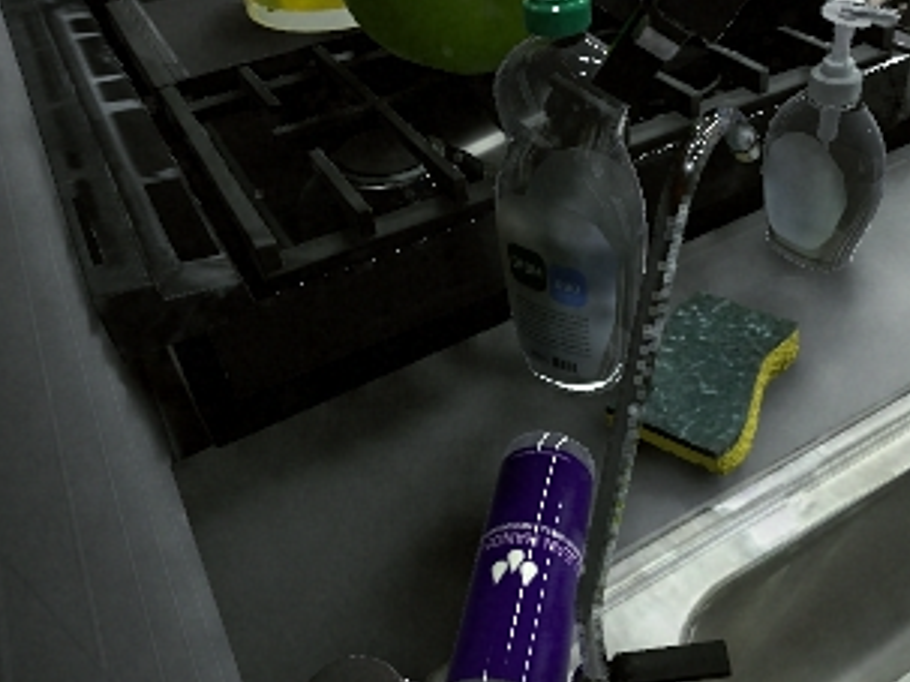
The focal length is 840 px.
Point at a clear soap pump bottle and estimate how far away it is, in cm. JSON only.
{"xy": [806, 160], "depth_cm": 52.3}
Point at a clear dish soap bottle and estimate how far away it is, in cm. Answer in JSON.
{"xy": [545, 109], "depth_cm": 37.8}
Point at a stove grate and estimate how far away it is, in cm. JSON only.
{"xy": [367, 232], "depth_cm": 46.9}
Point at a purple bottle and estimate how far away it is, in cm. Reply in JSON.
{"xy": [551, 476], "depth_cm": 38.9}
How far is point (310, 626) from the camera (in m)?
0.394
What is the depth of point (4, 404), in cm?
19.1
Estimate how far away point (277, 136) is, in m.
0.540
